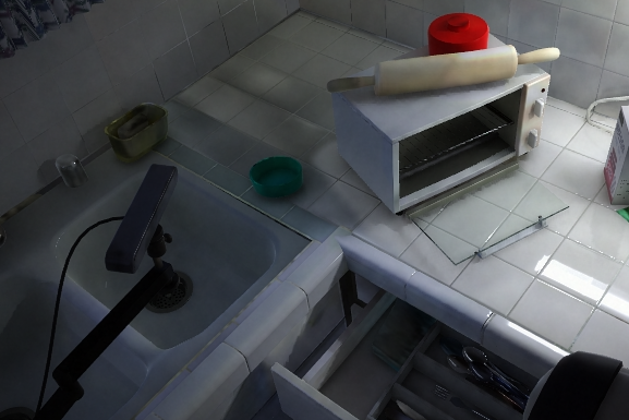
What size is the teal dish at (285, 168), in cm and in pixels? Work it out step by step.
Real size ≈ 11.0 cm
Opposite edges: (249, 176), (302, 176)
Size in pixels = 302 − 249 = 53 px
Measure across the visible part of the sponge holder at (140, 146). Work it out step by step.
Real size ≈ 14.3 cm
Opposite edges: (112, 149), (167, 112)
Size in pixels = √((167 − 112)² + (149 − 112)²) = 66 px
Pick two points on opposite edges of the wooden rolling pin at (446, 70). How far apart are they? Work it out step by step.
Real size ≈ 43.2 cm
Opposite edges: (327, 86), (559, 55)
Size in pixels = √((559 − 327)² + (86 − 55)²) = 234 px
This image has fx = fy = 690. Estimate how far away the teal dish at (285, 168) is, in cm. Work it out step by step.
Distance = focal length × real size / size in pixels = 690 × 11.0 / 53 = 143.2 cm
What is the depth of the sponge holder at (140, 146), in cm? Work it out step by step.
Distance = focal length × real size / size in pixels = 690 × 14.3 / 66 = 149.5 cm
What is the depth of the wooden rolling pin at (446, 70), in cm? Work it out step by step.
Distance = focal length × real size / size in pixels = 690 × 43.2 / 234 = 127.4 cm
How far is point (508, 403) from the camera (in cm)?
122.9
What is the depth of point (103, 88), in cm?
149.1
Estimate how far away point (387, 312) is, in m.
1.393
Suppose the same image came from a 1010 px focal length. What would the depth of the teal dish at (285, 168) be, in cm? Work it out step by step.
Distance = focal length × real size / size in pixels = 1010 × 11.0 / 53 = 209.6 cm
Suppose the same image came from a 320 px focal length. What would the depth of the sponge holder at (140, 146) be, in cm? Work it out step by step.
Distance = focal length × real size / size in pixels = 320 × 14.3 / 66 = 69.3 cm
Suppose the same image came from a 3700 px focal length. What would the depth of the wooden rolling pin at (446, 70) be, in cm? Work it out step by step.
Distance = focal length × real size / size in pixels = 3700 × 43.2 / 234 = 683.1 cm
